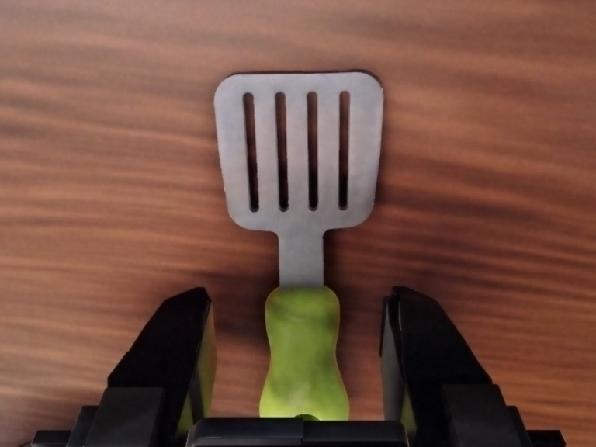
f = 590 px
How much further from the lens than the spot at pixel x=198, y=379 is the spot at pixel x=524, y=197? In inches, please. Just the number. 0.8
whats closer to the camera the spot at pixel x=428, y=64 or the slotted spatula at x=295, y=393 spot at pixel x=428, y=64
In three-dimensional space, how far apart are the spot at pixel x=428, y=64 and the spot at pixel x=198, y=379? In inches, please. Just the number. 3.2
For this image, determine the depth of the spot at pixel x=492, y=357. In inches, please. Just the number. 6.5
